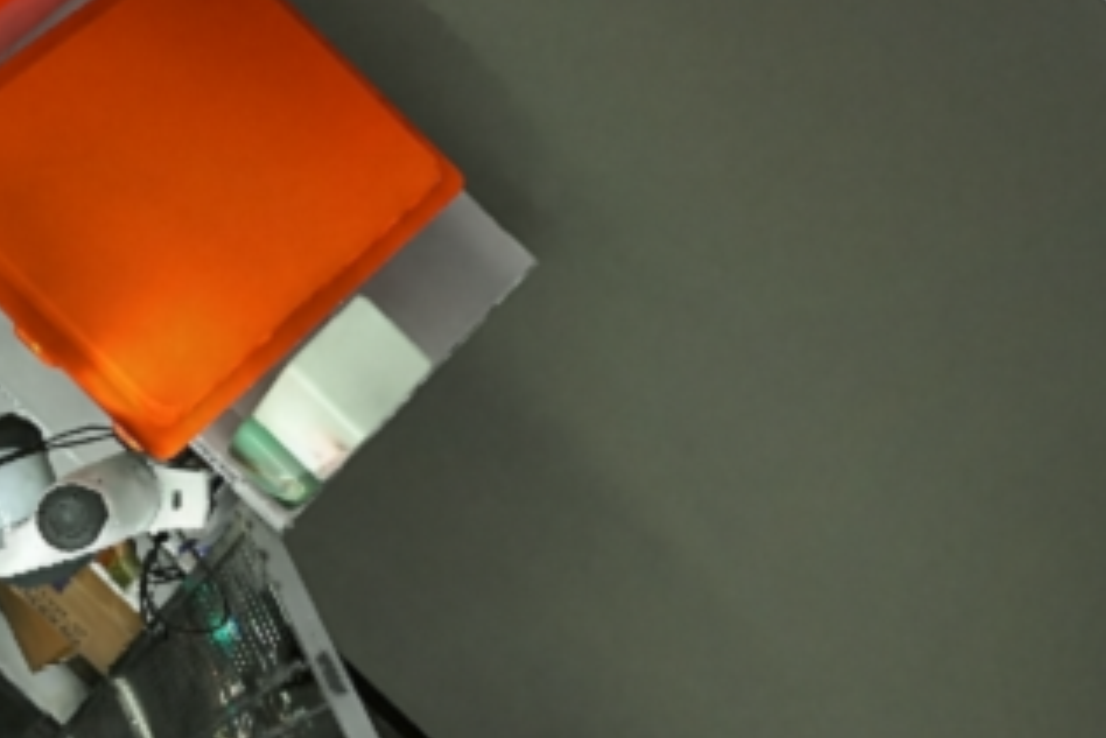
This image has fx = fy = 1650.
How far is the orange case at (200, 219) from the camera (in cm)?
156.8
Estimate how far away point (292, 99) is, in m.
1.61
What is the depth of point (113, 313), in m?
1.48
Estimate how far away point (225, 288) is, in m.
1.52
